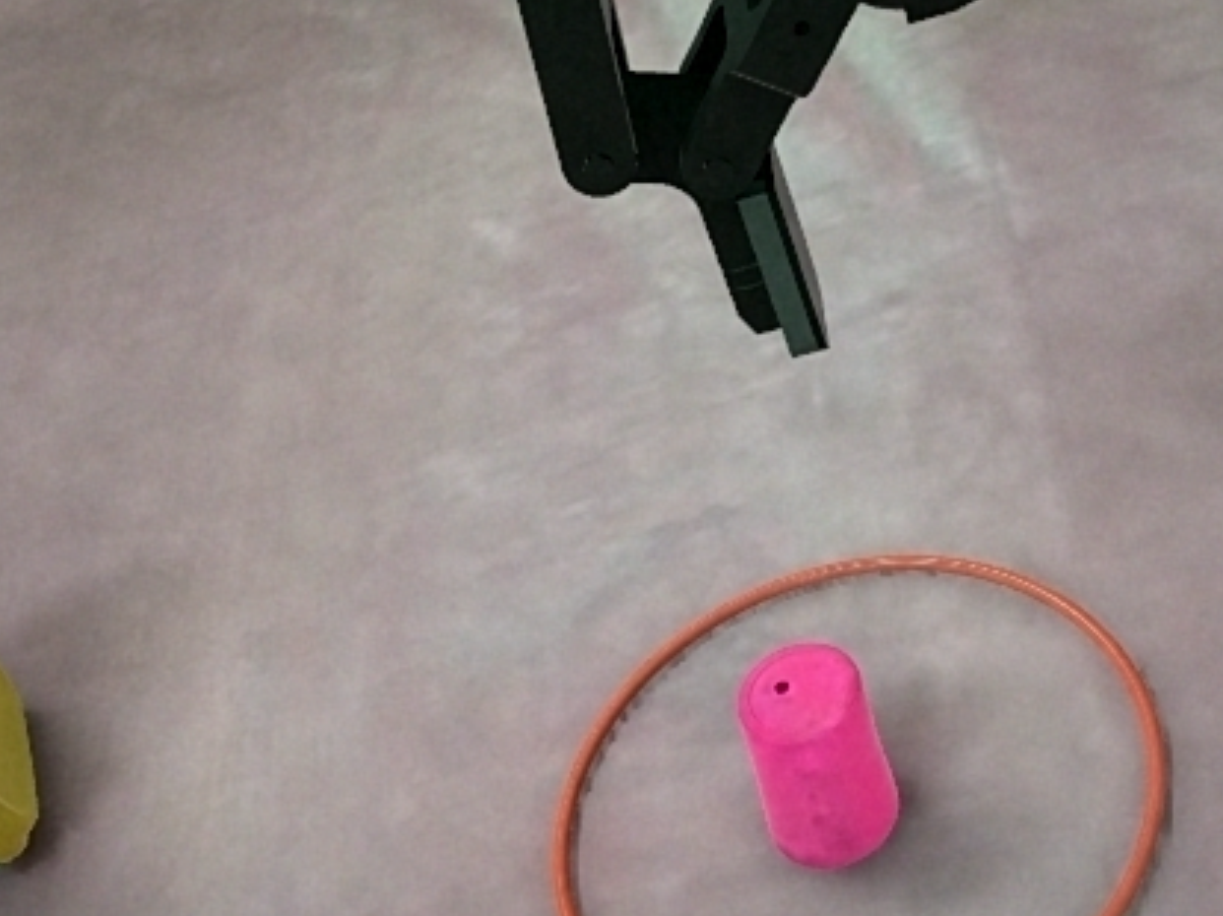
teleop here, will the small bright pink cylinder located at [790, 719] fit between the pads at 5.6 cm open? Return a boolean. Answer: True
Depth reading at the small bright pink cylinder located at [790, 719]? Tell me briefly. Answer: 41.5 cm.
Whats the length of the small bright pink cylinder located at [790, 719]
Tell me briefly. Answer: 5.2 cm end to end.
